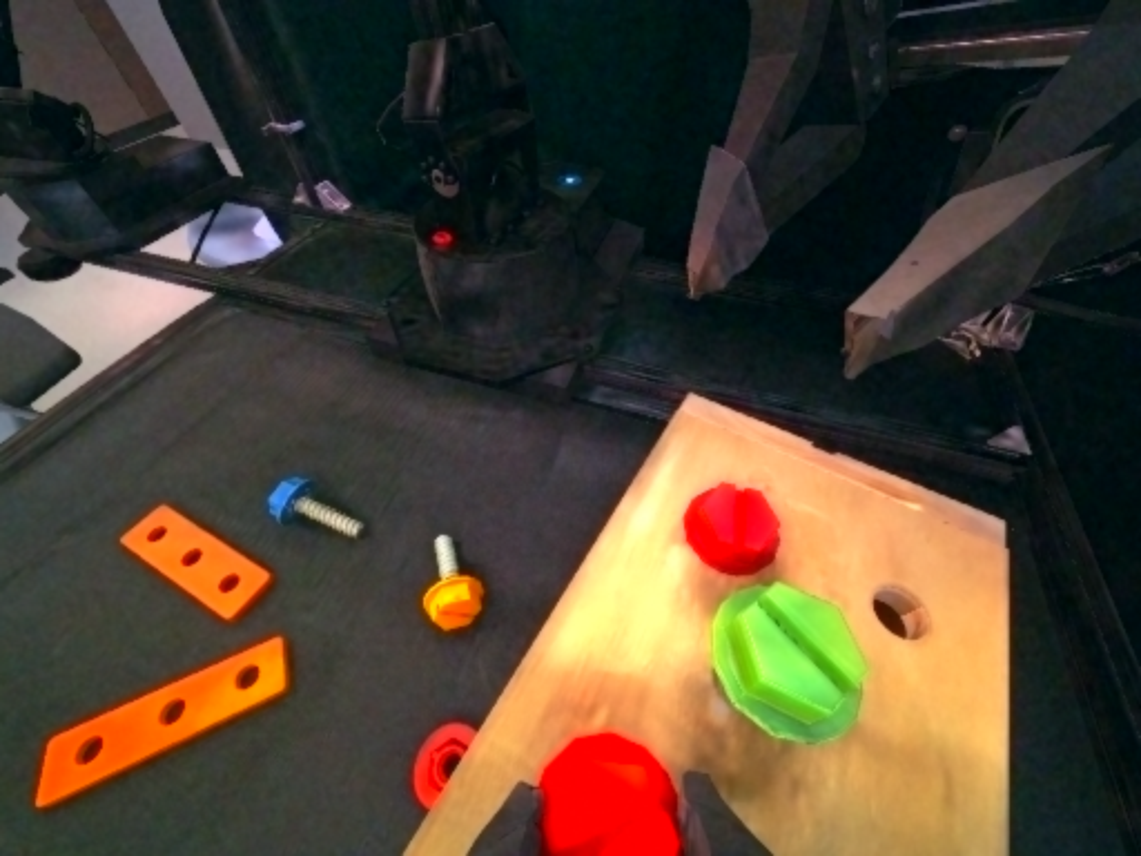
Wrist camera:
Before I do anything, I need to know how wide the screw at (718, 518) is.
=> roughly 30mm
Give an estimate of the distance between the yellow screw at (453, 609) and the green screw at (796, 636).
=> roughly 191mm
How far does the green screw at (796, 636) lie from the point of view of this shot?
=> roughly 99mm
